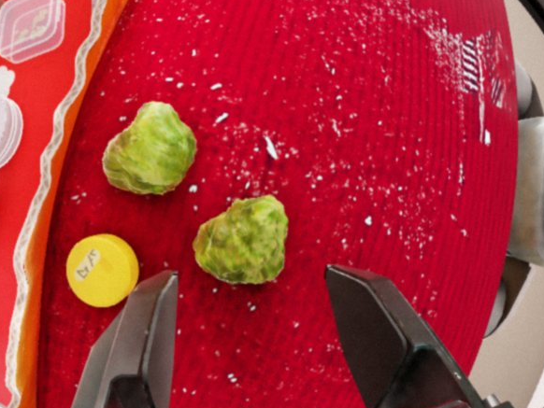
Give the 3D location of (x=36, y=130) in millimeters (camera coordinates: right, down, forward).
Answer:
(-109, -37, 116)

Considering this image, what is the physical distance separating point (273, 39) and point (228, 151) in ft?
0.21

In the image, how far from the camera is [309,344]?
0.14 meters

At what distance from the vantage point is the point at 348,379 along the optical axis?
0.14 meters

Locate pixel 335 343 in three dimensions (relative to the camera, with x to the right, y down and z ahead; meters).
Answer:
(0.032, 0.068, 0.142)

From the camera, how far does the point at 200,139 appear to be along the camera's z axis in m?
0.14

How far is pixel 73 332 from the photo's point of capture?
0.12 metres

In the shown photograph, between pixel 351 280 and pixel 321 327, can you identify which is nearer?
pixel 351 280

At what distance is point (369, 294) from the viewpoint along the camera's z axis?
0.248 ft

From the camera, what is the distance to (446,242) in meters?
0.16

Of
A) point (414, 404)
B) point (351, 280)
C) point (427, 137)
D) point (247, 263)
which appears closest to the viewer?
point (414, 404)

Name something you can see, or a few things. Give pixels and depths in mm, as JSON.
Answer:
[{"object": "yellow bottle cap", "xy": [107, 259], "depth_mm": 113}]

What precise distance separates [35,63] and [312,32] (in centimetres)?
14.4

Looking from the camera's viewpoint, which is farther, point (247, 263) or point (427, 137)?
point (427, 137)

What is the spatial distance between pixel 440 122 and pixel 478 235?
0.07m

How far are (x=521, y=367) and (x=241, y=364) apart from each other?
1.77 metres

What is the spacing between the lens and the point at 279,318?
138mm

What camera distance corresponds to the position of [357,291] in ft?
0.27
